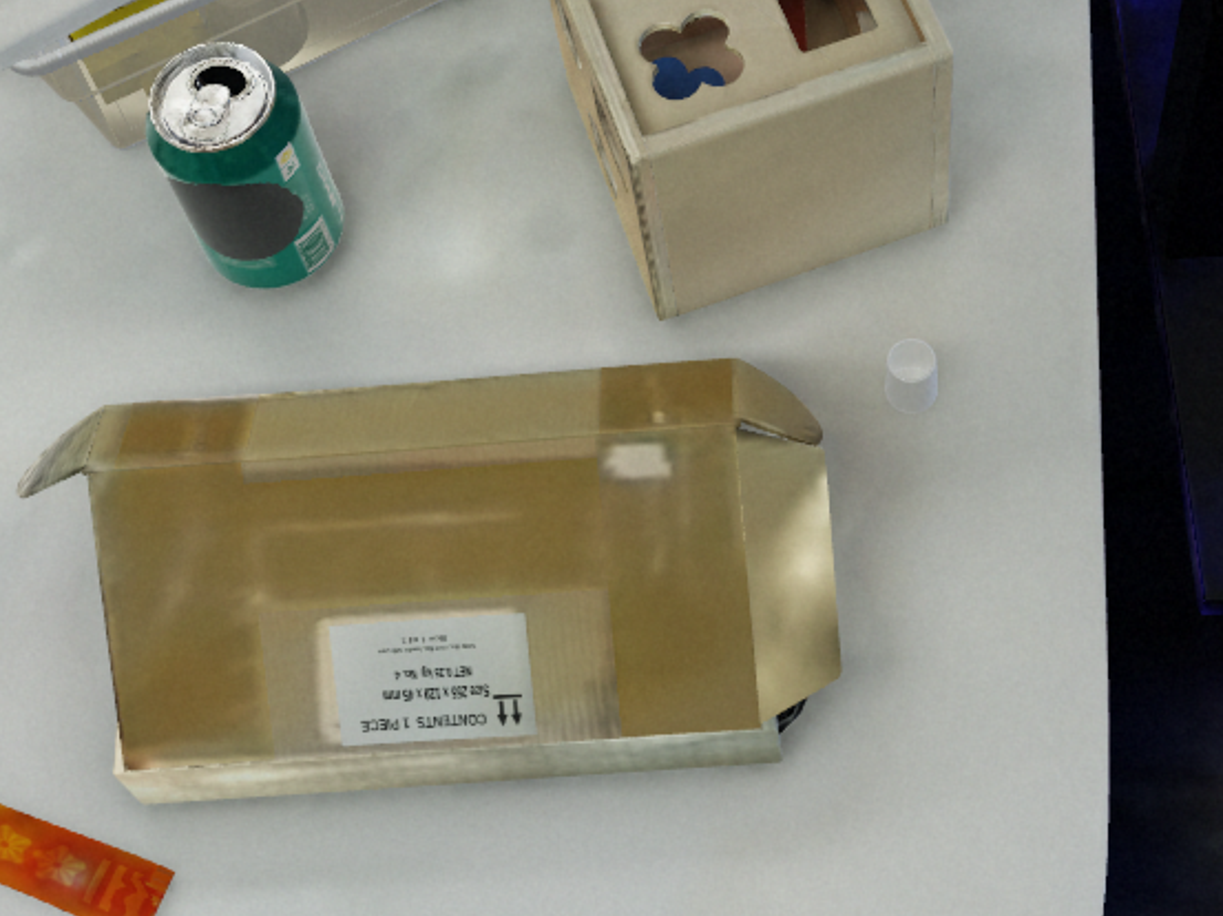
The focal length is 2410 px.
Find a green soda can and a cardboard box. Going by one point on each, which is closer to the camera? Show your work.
Green soda can: pixel (248, 224), depth ≈ 103.3 cm
Cardboard box: pixel (359, 534), depth ≈ 91.9 cm
Depths: 91.9 < 103.3
Closer: cardboard box
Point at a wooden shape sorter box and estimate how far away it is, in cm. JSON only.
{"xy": [726, 204], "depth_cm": 99.9}
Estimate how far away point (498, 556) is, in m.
0.918
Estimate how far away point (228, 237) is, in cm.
104.3
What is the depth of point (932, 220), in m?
1.072
